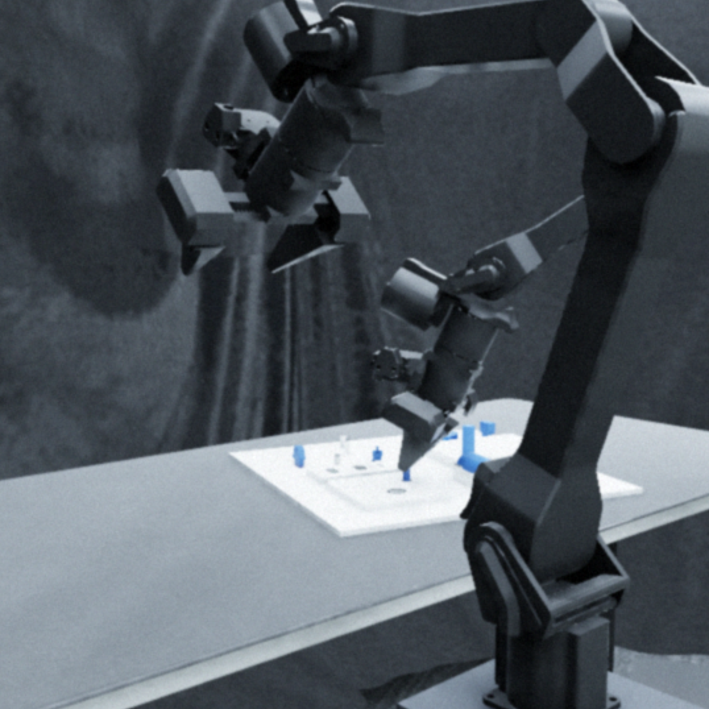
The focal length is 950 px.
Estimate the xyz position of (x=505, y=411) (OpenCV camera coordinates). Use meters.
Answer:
(0.258, 0.098, 1.622)

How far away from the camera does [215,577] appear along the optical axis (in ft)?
2.751

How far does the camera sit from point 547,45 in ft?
1.773

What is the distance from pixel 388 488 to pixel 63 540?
351 mm

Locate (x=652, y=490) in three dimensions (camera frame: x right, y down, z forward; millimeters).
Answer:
(351, 161, 1114)

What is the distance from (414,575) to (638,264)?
41.7cm

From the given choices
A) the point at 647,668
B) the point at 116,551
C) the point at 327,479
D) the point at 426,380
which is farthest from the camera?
the point at 647,668

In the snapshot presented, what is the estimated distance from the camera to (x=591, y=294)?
0.538 meters

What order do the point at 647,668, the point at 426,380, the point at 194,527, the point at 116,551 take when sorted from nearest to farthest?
the point at 116,551, the point at 194,527, the point at 426,380, the point at 647,668

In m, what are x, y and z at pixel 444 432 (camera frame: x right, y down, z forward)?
(0.101, 0.088, 1.062)

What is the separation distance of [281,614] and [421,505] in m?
0.313

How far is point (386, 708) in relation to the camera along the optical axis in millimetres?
2122

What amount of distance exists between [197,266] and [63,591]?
11.66 inches

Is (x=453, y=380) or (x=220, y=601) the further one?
(x=453, y=380)

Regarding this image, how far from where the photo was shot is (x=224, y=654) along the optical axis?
0.691 metres

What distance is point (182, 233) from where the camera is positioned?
2.383 ft

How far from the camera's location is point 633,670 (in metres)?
2.297

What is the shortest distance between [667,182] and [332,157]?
30.3 centimetres

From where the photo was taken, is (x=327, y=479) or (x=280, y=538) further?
(x=327, y=479)

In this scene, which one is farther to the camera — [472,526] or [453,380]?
[453,380]

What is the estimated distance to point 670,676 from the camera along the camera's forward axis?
2260 mm

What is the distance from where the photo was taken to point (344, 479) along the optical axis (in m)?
1.117

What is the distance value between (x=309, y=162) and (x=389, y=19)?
0.437ft
